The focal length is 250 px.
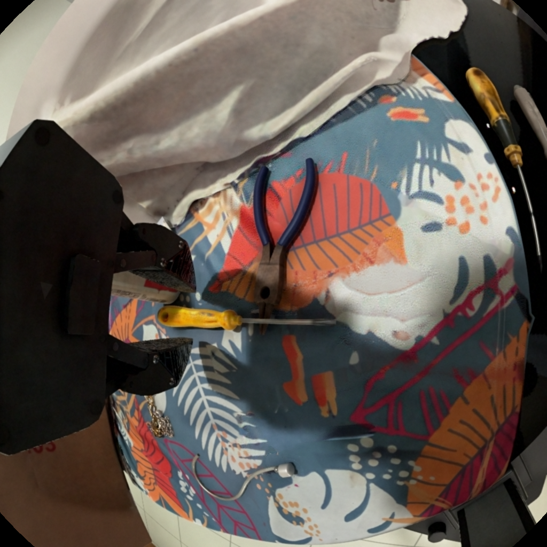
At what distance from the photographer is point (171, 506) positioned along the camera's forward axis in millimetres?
176

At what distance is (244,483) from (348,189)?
0.237m

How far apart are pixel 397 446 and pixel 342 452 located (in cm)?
3.6

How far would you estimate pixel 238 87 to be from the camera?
0.154m

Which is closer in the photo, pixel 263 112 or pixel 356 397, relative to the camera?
pixel 356 397

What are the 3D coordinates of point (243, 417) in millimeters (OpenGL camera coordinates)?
(-22, -109, -166)

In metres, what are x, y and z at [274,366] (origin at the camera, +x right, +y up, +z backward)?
(0.001, -0.063, -0.163)

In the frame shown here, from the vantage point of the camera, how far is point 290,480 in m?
0.137

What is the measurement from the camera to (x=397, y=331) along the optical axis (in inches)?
5.11

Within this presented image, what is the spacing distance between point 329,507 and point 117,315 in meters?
0.312

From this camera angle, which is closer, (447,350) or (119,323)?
(447,350)

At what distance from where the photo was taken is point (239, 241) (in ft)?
0.654

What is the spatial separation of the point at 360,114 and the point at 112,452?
1.496ft

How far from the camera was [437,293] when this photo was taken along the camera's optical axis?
0.122 m

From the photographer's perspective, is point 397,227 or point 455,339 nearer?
point 455,339

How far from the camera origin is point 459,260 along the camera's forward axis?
118 mm

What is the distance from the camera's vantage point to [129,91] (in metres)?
0.124
